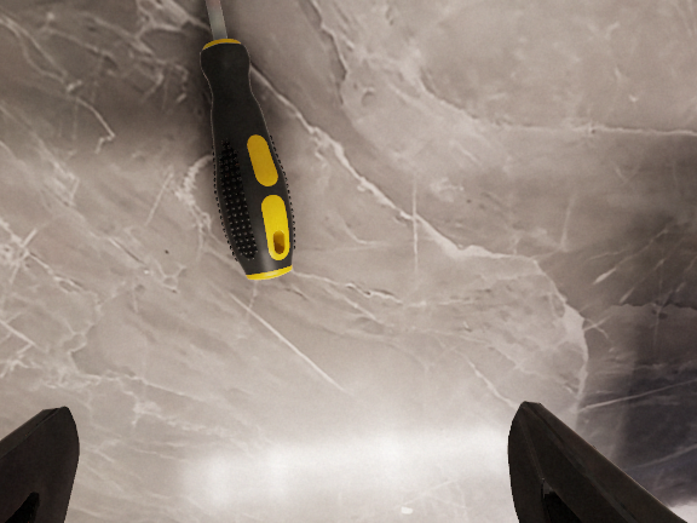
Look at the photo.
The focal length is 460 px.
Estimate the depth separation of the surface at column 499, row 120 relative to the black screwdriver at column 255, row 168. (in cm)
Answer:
3.8 cm
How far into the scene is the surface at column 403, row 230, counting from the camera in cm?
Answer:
19.4 cm
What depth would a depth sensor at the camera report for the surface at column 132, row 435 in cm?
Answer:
18.8 cm
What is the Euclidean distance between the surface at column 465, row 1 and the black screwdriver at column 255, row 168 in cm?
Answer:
10.7 cm
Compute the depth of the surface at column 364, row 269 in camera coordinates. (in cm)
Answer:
19.4 cm
